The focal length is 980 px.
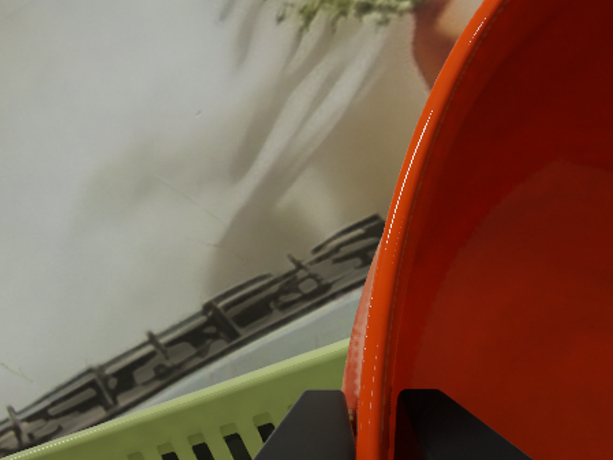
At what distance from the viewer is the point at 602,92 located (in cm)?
14.7

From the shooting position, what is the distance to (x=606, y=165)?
6.20 inches

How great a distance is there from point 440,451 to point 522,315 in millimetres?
71

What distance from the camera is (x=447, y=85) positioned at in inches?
3.56

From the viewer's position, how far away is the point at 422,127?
3.48 inches

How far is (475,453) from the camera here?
0.08 metres

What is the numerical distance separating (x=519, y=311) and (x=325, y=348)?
260mm

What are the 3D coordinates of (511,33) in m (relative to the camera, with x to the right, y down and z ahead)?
(0.021, -0.020, 0.103)

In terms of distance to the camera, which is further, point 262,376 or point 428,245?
point 262,376

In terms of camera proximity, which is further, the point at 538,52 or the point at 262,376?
the point at 262,376

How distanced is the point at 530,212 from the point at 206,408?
31.0 centimetres

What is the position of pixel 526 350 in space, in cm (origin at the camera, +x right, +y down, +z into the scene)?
(3.3, 1.8, 14.9)

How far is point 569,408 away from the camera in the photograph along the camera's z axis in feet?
0.50

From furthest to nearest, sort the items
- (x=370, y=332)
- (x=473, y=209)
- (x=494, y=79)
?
(x=473, y=209) > (x=494, y=79) > (x=370, y=332)

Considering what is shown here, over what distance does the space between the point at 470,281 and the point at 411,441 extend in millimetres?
57

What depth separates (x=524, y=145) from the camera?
0.14 meters

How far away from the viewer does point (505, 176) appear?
144 millimetres

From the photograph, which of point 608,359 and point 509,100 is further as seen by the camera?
point 608,359

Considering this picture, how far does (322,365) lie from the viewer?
403mm

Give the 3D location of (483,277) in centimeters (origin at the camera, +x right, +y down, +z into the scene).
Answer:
(2.6, 0.7, 14.4)

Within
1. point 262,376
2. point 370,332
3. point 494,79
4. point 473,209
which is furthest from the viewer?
point 262,376

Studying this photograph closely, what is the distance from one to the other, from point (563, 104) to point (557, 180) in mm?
14
